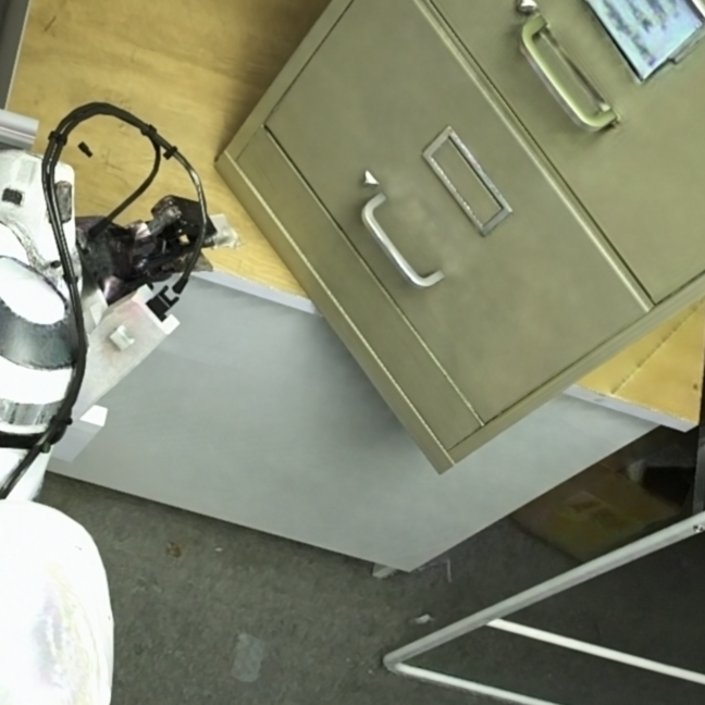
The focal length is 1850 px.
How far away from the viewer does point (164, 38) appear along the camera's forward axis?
1877 millimetres

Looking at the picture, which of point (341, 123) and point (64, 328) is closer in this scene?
point (64, 328)

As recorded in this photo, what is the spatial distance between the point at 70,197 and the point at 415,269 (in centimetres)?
44.0

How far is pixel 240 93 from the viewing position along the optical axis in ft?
6.20

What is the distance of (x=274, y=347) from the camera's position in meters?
2.01

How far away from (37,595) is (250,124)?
84.9cm

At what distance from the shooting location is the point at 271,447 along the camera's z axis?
2291mm

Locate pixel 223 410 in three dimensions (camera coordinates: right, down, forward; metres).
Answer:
(-0.154, 0.069, 2.206)

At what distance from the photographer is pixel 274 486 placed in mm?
2419

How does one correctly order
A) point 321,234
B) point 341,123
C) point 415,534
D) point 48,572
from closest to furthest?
1. point 48,572
2. point 341,123
3. point 321,234
4. point 415,534

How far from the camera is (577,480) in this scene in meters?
2.69

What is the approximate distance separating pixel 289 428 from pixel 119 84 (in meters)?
0.55

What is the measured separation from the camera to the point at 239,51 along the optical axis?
190.4 centimetres

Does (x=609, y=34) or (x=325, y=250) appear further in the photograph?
(x=325, y=250)

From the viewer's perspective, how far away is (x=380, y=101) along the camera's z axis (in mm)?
1577

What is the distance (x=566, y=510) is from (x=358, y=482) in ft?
1.76

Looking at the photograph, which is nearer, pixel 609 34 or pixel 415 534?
pixel 609 34

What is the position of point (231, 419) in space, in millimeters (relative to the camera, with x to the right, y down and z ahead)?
(-146, 81, 2227)

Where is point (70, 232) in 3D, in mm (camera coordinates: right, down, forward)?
(-201, -85, 1318)

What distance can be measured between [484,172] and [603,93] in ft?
0.59

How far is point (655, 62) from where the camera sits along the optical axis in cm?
129.2

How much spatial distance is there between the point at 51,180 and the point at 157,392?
1037mm

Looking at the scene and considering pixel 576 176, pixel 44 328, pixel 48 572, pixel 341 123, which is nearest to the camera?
pixel 48 572
